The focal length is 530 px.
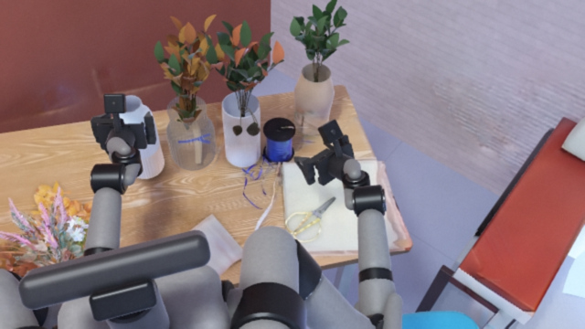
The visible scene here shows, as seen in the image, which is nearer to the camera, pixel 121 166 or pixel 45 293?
pixel 45 293

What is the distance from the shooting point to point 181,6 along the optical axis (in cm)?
201.8

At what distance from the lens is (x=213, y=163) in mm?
1467

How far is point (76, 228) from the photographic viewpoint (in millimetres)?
1235

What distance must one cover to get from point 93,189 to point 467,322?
42.53 inches

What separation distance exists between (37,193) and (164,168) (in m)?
0.324

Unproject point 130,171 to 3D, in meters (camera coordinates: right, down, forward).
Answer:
(-0.326, 0.014, 1.062)

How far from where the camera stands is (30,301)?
0.486 m

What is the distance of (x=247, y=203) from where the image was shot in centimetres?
139.0

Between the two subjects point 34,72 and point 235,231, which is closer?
point 235,231

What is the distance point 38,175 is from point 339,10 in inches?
35.44

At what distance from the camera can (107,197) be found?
1016mm

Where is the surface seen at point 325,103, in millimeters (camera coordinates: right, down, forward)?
(91, -166, 1442)

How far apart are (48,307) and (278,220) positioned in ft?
2.292

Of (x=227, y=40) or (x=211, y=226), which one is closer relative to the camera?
(x=227, y=40)

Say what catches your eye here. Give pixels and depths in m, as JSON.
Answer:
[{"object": "blue ribbon spool", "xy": [275, 137], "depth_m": 1.403}, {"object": "dark green leafy branches", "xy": [313, 45], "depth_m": 1.346}, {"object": "wrapping paper sheet", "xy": [405, 246], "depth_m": 1.330}]

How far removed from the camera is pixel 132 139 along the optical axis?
116.2 cm

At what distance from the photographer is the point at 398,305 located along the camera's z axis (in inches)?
36.06
